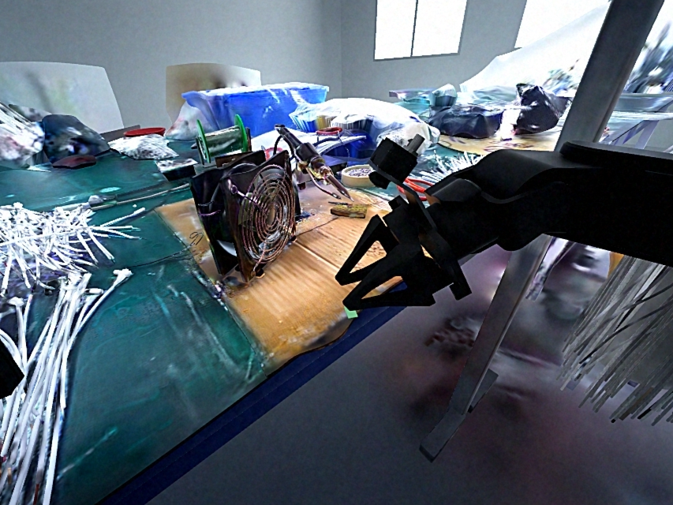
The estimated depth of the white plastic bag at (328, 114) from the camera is 806 millimeters.
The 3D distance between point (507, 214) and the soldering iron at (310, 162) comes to 240 millimeters.
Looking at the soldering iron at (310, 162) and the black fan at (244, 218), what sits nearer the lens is the black fan.
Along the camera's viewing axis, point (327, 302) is 309 millimeters out.
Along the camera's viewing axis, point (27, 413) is 199 millimeters out.
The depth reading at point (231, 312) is 296 millimeters.
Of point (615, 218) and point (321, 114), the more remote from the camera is point (321, 114).
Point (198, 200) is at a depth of 283 millimeters.
